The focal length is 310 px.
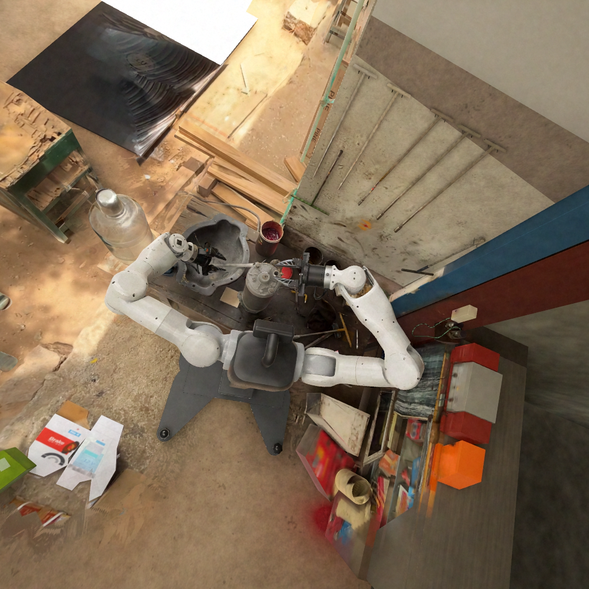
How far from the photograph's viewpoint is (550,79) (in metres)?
0.658

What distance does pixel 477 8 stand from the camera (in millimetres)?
607

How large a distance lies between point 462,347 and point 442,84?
1.251m

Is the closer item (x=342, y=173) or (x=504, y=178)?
(x=504, y=178)

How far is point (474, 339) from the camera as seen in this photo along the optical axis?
1696 millimetres

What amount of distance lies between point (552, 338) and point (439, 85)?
4.839ft

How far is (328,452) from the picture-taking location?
1.934 m

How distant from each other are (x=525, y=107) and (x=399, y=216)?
0.490 m

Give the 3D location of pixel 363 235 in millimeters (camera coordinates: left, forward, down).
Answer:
(-294, 1347, -252)

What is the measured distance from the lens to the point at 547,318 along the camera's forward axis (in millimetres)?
1458

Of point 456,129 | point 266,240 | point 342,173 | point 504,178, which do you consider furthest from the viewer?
point 266,240

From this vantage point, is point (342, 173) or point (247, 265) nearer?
point (342, 173)

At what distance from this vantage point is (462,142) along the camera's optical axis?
84.4 cm

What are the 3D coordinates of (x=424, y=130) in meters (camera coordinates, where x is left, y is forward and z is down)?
(-0.353, 0.854, -0.444)

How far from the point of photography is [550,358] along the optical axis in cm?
180.3

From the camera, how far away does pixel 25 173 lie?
1.921 metres

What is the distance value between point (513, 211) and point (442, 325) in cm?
78.8
